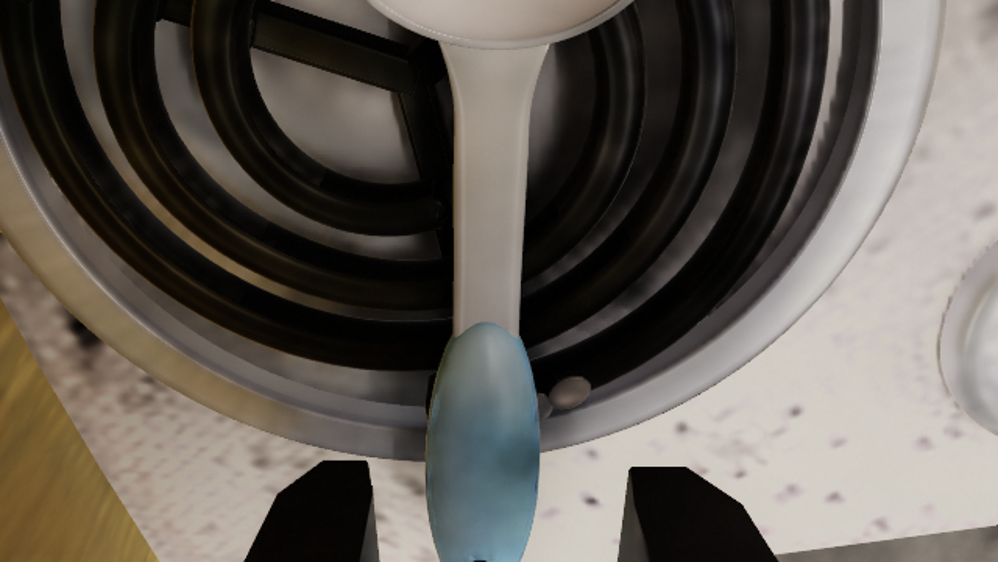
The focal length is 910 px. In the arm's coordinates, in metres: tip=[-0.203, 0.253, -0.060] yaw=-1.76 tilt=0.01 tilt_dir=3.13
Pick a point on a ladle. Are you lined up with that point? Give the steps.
Ladle: pixel (474, 367)
Where the gripper would land: (503, 464)
Offset right in the image ≈ -0.004 m
Offset up in the image ≈ 0.017 m
Image right, in the arm's axes = (cos(yaw), sin(yaw)) = (cos(-1.76), sin(-1.76)) = (-0.188, -0.982)
Image up, in the arm's axes = (-sin(yaw), cos(yaw)) = (0.982, -0.188)
Move = offset right × image right + offset up × image up = -0.004 × (-0.188, -0.982) + 0.017 × (0.982, -0.188) = (0.017, 0.001) m
New position = tip + move = (-0.203, 0.253) + (0.017, 0.001) = (-0.186, 0.254) m
Length of the move = √(0.017² + 0.001²) = 0.017 m
Lined up (within 0.02 m)? 0.017 < 0.02, so yes
